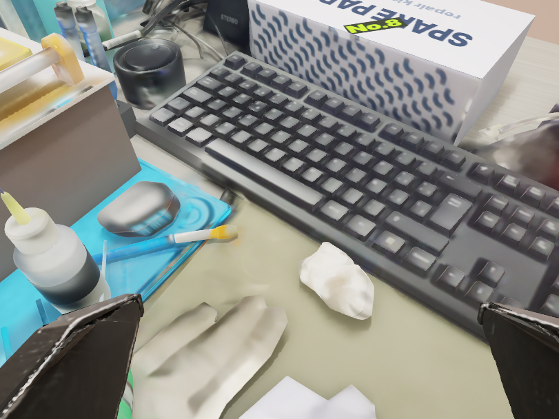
[INFO] lens-to-spot at (452, 369) distance: 257 mm
[INFO] the crumpled white tissue located at (342, 283) observed depth: 272 mm
[INFO] farther from viewpoint the glove located at (165, 409) vs the blue brush located at (163, 240): the blue brush
[INFO] 3D distance between the blue brush located at (163, 240) and the crumpled white tissue located at (342, 283): 137 mm
[INFO] Distance (the spot at (262, 53), the glove located at (165, 409)): 358 mm
[INFO] depth to the spot at (157, 411): 244 mm
[INFO] the spot at (134, 401) vs the spot at (303, 69) farther: the spot at (303, 69)
[INFO] the spot at (382, 262) camera range: 297 mm
